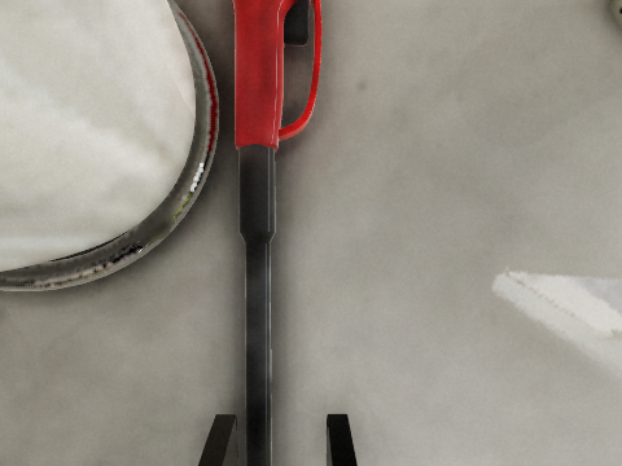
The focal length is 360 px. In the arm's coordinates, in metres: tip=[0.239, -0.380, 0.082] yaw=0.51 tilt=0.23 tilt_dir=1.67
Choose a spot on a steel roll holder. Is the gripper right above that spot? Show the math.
Steel roll holder: pixel (185, 196)
Where the gripper would land: (280, 411)
Offset right in the image ≈ -0.036 m
Offset up in the image ≈ 0.087 m
Image right, in the arm's axes = (cos(yaw), sin(yaw)) = (cos(0.51), sin(0.51)) = (0.873, 0.488)
Image up, in the arm's axes = (-sin(yaw), cos(yaw)) = (-0.488, 0.873)
Move = offset right × image right + offset up × image up = -0.036 × (0.873, 0.488) + 0.087 × (-0.488, 0.873) = (-0.074, 0.058) m
Target = tip + move = (0.239, -0.380) + (-0.074, 0.058) = (0.165, -0.322) m
Distance to move = √((-0.074)² + 0.058²) = 0.094 m
Lined up (within 0.02 m)? 0.094 ≥ 0.02, so no
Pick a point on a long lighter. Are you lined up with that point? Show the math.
Long lighter: pixel (257, 91)
Where the gripper would land: (280, 411)
Offset right in the image ≈ -0.009 m
Offset up in the image ≈ 0.123 m
Image right, in the arm's axes = (cos(yaw), sin(yaw)) = (cos(0.51), sin(0.51)) = (0.873, 0.488)
Image up, in the arm's axes = (-sin(yaw), cos(yaw)) = (-0.488, 0.873)
Move = offset right × image right + offset up × image up = -0.009 × (0.873, 0.488) + 0.123 × (-0.488, 0.873) = (-0.068, 0.103) m
Target = tip + move = (0.239, -0.380) + (-0.068, 0.103) = (0.171, -0.277) m
Distance to move = √((-0.068)² + 0.103²) = 0.123 m
Lined up (within 0.02 m)? 0.123 ≥ 0.02, so no
